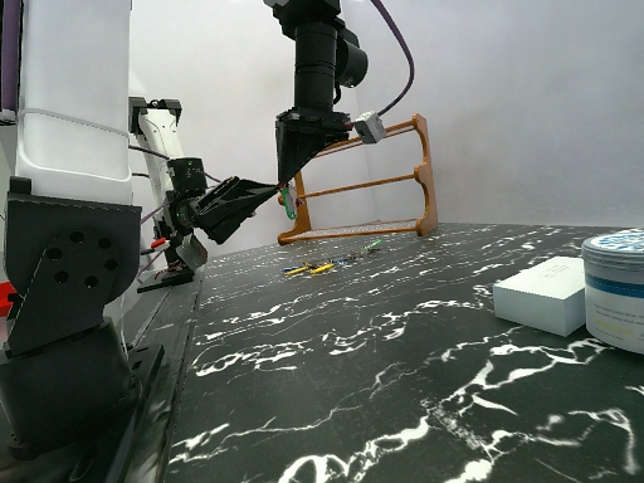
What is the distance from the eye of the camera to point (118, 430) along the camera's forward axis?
17.3cm

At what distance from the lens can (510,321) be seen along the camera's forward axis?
26.1cm

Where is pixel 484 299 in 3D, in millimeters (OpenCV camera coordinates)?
(178, 64, 313)

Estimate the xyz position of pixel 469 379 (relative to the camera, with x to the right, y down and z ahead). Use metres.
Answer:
(0.102, 0.095, 0.198)

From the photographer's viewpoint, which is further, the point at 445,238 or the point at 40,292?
the point at 445,238

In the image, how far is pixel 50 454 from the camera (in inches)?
6.42

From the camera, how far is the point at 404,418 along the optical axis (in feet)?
0.573

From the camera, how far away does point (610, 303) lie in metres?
0.197

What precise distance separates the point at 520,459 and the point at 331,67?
17.02 inches

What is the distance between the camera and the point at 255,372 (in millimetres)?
251

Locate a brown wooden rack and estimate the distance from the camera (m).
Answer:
(430,216), 0.794 m

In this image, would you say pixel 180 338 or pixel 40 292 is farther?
pixel 180 338

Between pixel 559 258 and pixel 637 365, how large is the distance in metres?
0.148

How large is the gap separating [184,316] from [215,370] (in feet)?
0.709

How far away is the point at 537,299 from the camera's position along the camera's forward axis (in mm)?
235

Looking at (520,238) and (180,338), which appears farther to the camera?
(520,238)

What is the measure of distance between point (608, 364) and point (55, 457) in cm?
34.1

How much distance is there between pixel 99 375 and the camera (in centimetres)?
18.1
